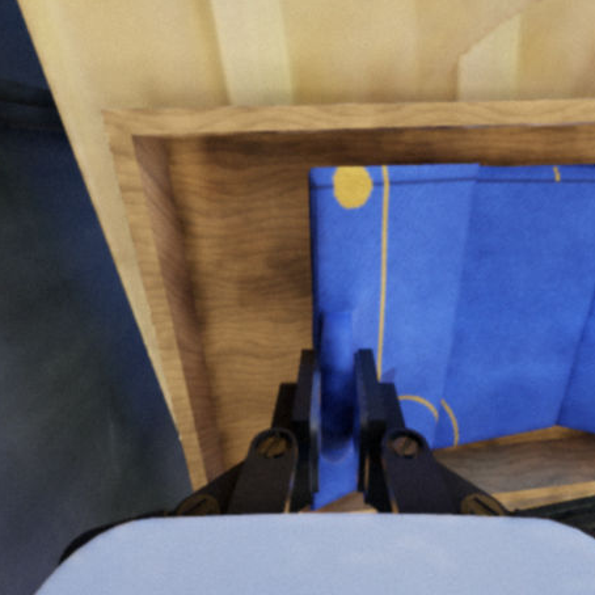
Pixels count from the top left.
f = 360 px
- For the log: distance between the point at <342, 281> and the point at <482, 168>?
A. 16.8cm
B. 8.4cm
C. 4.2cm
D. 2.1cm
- B. 8.4cm
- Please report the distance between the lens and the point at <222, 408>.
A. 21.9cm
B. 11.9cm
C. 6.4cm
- A. 21.9cm
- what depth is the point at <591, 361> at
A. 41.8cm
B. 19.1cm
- B. 19.1cm
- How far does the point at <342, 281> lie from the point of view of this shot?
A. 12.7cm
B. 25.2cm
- A. 12.7cm
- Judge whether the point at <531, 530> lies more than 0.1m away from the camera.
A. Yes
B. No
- B. No
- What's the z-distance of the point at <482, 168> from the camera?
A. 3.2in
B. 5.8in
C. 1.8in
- B. 5.8in
